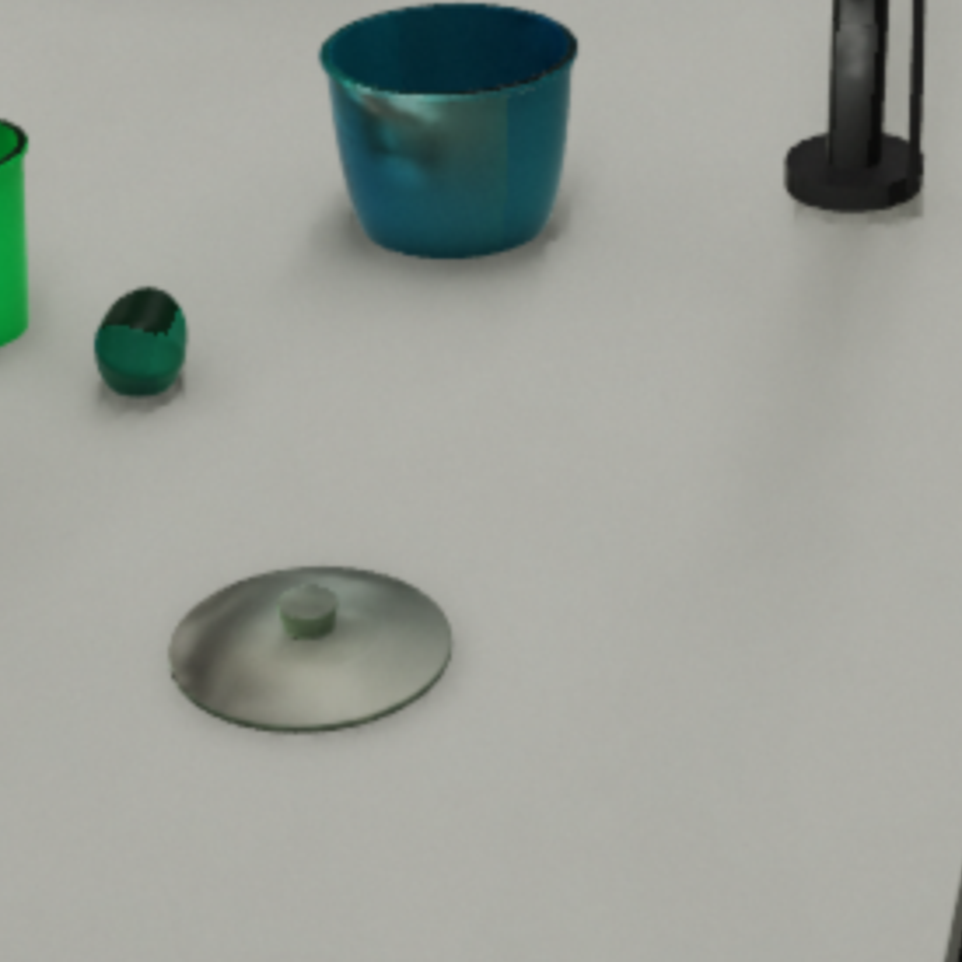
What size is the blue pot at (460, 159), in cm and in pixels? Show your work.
True span ≈ 9.6 cm
Opposite edges: (335, 131), (565, 131)
Span in pixels = 565 − 335 = 230 px
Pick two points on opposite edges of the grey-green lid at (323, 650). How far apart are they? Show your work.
True span ≈ 9.1 cm
Opposite edges: (167, 650), (451, 650)
Span in pixels = 451 − 167 = 284 px
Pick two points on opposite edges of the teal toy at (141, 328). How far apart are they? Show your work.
True span ≈ 4.4 cm
Opposite edges: (141, 287), (141, 398)
Span in pixels = 398 − 287 = 111 px
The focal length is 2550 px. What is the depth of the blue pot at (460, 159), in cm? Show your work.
Depth = focal length × true span ÷ span in pixels = 2550 × 9.6 ÷ 230 = 106.4 cm
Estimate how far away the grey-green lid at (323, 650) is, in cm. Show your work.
Depth = focal length × true span ÷ span in pixels = 2550 × 9.1 ÷ 284 = 81.7 cm
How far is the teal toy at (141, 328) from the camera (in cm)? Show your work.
Depth = focal length × true span ÷ span in pixels = 2550 × 4.4 ÷ 111 = 101.1 cm
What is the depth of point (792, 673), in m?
0.797
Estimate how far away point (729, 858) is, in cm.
71.9
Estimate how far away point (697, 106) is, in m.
1.204
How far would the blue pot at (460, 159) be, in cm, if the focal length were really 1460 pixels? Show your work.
Depth = focal length × true span ÷ span in pixels = 1460 × 9.6 ÷ 230 = 60.9 cm
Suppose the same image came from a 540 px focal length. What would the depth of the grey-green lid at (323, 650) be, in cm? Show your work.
Depth = focal length × true span ÷ span in pixels = 540 × 9.1 ÷ 284 = 17.3 cm
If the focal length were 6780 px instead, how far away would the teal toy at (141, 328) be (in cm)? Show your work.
Depth = focal length × true span ÷ span in pixels = 6780 × 4.4 ÷ 111 = 268.8 cm
